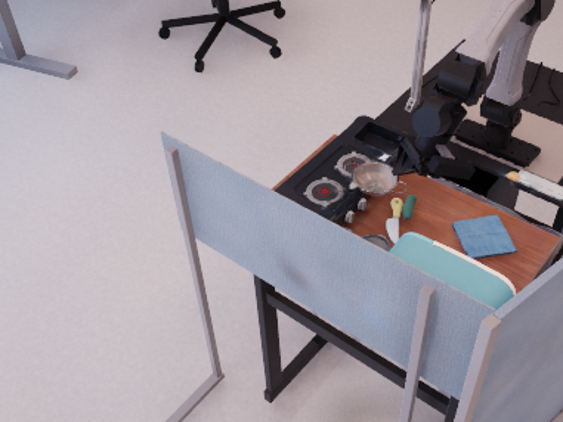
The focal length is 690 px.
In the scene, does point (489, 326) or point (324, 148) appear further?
point (324, 148)

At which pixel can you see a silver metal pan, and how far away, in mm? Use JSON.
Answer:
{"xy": [374, 176], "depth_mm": 1493}

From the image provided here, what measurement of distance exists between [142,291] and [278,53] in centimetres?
143.1

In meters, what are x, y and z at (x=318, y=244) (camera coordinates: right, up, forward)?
(0.070, -0.063, 1.308)

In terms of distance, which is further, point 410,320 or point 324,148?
point 324,148

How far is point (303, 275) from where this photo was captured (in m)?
1.412

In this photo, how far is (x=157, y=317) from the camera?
2.240 m

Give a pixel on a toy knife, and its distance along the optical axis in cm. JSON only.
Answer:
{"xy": [393, 235], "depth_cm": 147.7}

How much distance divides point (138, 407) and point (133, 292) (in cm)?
43.2

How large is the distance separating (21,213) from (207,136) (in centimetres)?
79.3

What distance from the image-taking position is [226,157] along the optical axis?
2784 millimetres

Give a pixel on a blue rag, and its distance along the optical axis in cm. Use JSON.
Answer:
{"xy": [483, 238], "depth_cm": 145.4}

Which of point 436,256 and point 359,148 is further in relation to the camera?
point 359,148

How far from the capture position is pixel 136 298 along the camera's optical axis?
2.299 metres

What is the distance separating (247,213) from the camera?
4.628 ft

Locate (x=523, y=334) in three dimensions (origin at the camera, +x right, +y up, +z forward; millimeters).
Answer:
(429, -218, 1223)

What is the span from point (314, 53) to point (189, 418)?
6.274 feet

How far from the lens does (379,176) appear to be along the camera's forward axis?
1.492 metres

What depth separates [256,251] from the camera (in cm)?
148.2

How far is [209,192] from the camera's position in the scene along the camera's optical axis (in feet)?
4.801
